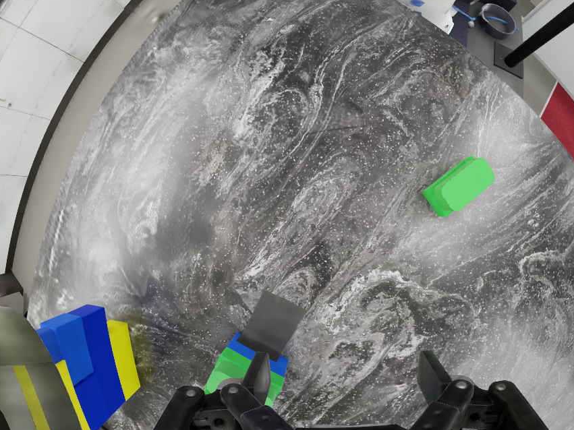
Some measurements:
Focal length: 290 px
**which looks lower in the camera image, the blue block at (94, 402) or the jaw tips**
The blue block at (94, 402).

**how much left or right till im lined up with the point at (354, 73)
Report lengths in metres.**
0.017 metres to the right.

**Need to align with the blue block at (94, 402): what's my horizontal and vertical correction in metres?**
0.261 metres to the left, 0.102 metres down.

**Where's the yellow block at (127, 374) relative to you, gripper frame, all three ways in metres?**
0.263 metres to the left, 0.104 metres down, 0.098 metres forward.

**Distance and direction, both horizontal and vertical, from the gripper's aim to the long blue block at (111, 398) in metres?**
0.263 metres to the left, 0.116 metres down.

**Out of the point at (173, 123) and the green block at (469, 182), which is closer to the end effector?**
The green block at (469, 182).

